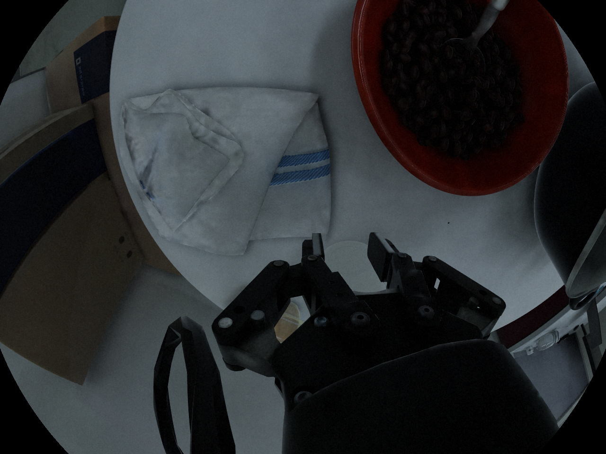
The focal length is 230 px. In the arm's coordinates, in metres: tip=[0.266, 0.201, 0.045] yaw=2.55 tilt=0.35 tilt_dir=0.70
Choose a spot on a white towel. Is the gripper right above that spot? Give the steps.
White towel: at (217, 199)
Spot straight below the gripper: (341, 205)
Error right in the picture ≈ -0.121 m
Error up in the picture ≈ 0.003 m
Picture right, in the arm's axes = (cos(yaw), sin(yaw)) = (cos(2.55), sin(2.55)) = (-0.830, 0.558)
Picture up, in the arm's axes = (-sin(yaw), cos(yaw)) = (-0.558, -0.830)
Move = error right × picture right + error up × picture up = -0.121 × (-0.830, 0.558) + 0.003 × (-0.558, -0.830) = (0.099, -0.070) m
New position = tip + move = (0.266, 0.201) + (0.099, -0.070) = (0.365, 0.131) m
Length of the move = √(0.099² + (-0.070)²) = 0.121 m
Lined up (within 0.02 m)? 0.121 ≥ 0.02, so no
